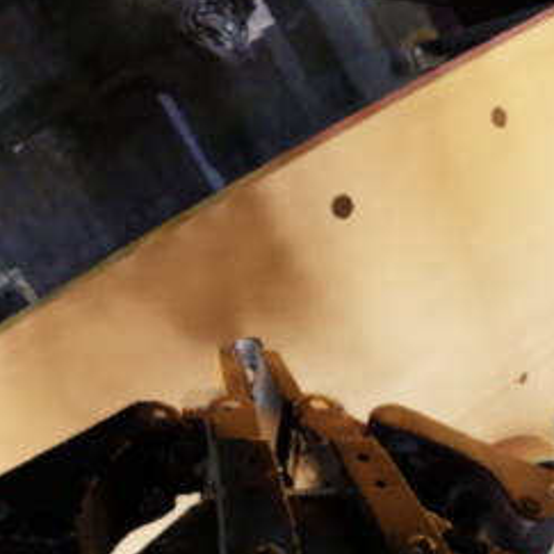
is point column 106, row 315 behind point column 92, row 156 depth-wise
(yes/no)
no
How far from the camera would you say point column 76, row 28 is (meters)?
0.858 m
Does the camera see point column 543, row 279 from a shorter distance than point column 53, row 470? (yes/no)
no
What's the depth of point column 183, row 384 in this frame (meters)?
0.199 m
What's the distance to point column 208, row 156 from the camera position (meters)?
1.014 m
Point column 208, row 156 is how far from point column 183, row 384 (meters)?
0.867 m
